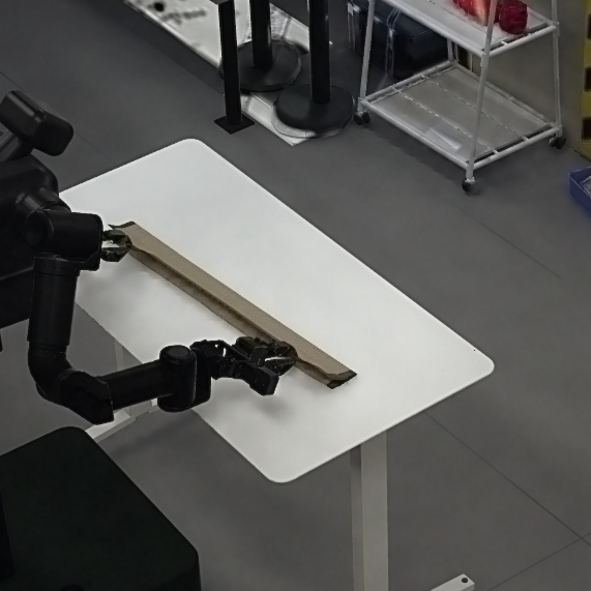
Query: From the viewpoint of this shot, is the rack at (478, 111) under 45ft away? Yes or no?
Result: Yes
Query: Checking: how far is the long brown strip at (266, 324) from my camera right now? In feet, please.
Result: 14.7ft
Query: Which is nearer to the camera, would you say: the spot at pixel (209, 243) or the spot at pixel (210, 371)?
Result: The spot at pixel (210, 371)
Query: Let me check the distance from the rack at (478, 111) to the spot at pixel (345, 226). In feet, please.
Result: 1.8ft
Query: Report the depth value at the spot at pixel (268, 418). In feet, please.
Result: 13.9ft
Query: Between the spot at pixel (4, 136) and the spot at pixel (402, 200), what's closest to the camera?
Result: The spot at pixel (4, 136)
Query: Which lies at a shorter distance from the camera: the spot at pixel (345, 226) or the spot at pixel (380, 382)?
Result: The spot at pixel (380, 382)
